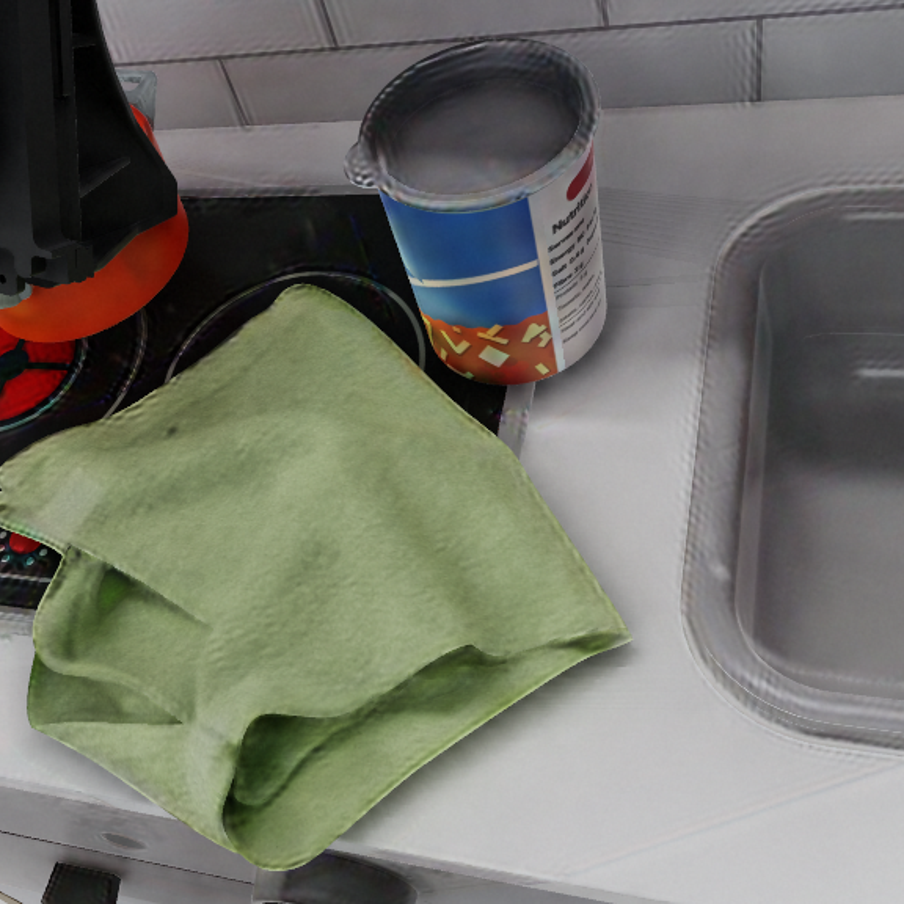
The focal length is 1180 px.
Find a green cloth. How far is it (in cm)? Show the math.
Pixel: (214, 620)
Edge pixels: (48, 735), (491, 432)
Size in pixels = √((491 - 48)² + (735 - 432)²) = 537 px
Physical size ≈ 15.5 cm
Depth = focal length × physical size / size in pixels = 1180 × 15.5 / 537 = 34.1 cm
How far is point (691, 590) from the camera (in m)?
0.317
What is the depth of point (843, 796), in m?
0.281
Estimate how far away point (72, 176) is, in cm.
31.4
